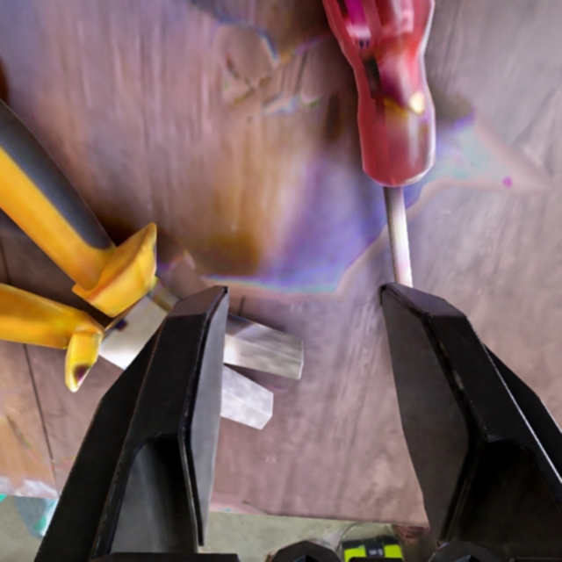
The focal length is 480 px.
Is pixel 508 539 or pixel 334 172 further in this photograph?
pixel 334 172

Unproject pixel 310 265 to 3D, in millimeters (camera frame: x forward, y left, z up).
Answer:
(169, -10, 5)

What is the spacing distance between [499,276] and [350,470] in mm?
115

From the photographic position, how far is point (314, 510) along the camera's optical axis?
0.242m

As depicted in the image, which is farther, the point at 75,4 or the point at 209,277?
the point at 209,277

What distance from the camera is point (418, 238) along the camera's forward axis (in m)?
0.162

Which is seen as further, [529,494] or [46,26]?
[46,26]

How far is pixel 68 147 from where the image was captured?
0.150 m

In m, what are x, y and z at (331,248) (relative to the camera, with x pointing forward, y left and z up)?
(0.165, -0.017, 0.011)

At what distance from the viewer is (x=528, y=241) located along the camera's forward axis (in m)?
0.162

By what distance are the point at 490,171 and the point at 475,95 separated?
0.080ft

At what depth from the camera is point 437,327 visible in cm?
7.6

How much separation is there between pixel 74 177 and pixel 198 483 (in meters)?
0.122

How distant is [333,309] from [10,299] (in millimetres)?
113

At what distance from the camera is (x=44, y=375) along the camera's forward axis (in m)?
0.200

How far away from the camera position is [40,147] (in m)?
0.142

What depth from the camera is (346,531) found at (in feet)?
5.095

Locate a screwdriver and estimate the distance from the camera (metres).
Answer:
(382, 46), 0.112 metres
